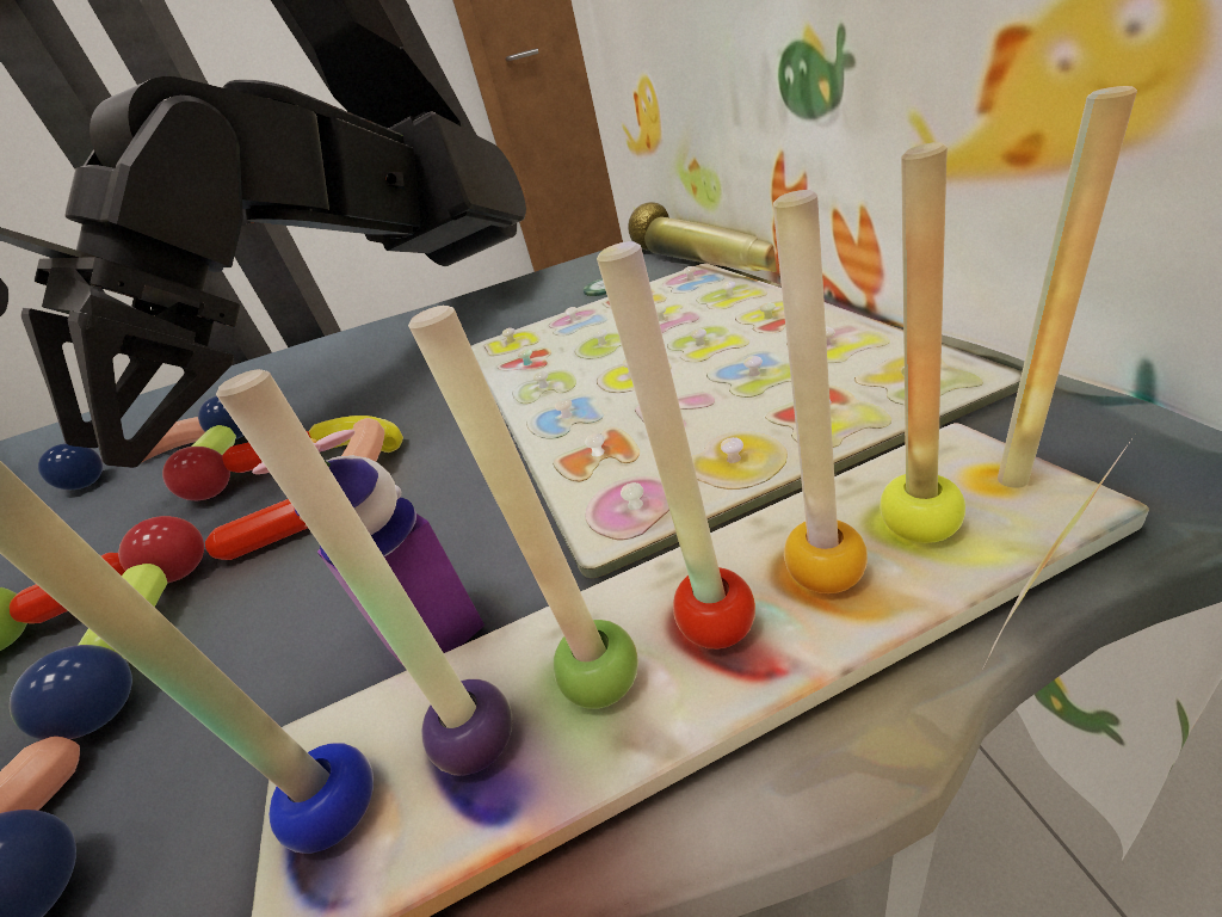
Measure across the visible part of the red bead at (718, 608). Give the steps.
Actual span ≈ 2.6 cm
Opposite edges: (675, 619), (754, 599)
Span in the image = √((754 - 675)² + (619 - 599)²) = 81 px
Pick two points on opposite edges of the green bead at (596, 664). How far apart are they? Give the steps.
Actual span ≈ 2.7 cm
Opposite edges: (558, 686), (634, 644)
Span in the image = √((634 - 558)² + (686 - 644)²) = 87 px
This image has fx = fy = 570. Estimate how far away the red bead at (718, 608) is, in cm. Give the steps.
Depth = focal length · actual span / span in the image = 570 · 2.6 / 81 = 18.3 cm
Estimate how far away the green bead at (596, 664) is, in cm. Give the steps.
Depth = focal length · actual span / span in the image = 570 · 2.7 / 87 = 17.7 cm
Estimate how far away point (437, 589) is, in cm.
20.7
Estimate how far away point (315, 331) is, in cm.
68.6
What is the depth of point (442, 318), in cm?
11.2
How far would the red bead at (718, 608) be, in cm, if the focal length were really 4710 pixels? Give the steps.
Depth = focal length · actual span / span in the image = 4710 · 2.6 / 81 = 151.2 cm
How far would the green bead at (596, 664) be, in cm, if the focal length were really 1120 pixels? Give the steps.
Depth = focal length · actual span / span in the image = 1120 · 2.7 / 87 = 34.8 cm
